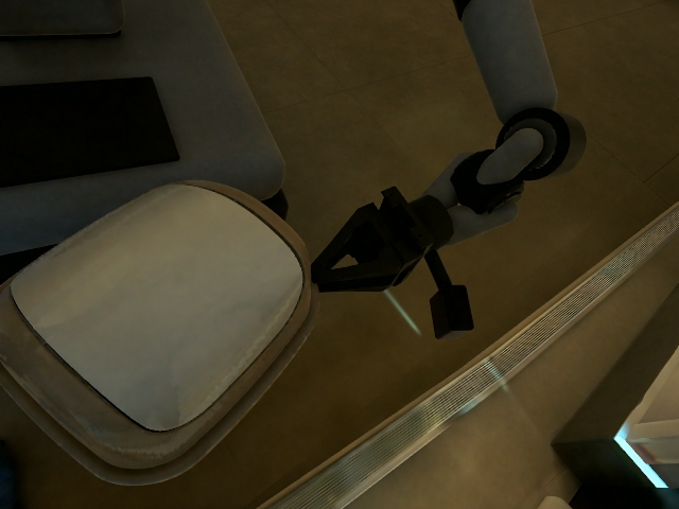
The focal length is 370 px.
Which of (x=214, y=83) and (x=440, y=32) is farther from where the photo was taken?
(x=440, y=32)

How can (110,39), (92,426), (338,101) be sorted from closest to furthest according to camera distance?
1. (92,426)
2. (110,39)
3. (338,101)

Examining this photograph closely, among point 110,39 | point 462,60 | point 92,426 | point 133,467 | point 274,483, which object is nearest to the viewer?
point 92,426

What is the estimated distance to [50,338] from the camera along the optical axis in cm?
19.2

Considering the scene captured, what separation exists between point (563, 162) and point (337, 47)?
83.6cm

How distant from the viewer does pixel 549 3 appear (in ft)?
4.867

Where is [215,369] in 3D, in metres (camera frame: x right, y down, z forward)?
(-0.071, 0.066, 0.215)

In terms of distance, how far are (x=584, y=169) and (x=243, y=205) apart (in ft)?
3.374

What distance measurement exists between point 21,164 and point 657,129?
5.187 ft

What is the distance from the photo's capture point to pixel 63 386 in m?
0.183

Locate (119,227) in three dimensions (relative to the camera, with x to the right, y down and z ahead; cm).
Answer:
(-14.9, -1.8, 25.2)

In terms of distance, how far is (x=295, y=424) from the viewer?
20.30 inches

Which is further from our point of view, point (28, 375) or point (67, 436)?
point (67, 436)

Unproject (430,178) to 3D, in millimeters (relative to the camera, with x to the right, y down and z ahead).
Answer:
(200, -167, 823)

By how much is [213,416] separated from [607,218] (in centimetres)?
99.7

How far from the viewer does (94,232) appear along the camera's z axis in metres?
0.258

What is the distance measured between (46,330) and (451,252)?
65.6 centimetres

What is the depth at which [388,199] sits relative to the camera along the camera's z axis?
1.084 ft

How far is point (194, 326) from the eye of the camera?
206 mm

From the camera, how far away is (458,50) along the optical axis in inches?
44.56

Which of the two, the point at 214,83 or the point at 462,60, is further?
the point at 462,60

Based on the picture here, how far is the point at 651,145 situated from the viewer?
1123 mm

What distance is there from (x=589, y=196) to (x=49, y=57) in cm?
109.6
